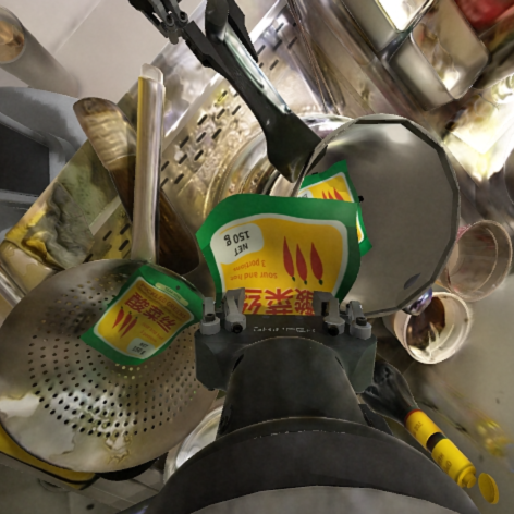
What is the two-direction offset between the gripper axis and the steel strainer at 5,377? Move 366 millimetres left and 143 millimetres down to align with the steel strainer.
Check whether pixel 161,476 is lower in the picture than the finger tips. Yes.
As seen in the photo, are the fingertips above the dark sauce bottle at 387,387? Yes.
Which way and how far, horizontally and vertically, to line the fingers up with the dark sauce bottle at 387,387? I'd say 195 millimetres right and 216 millimetres down.
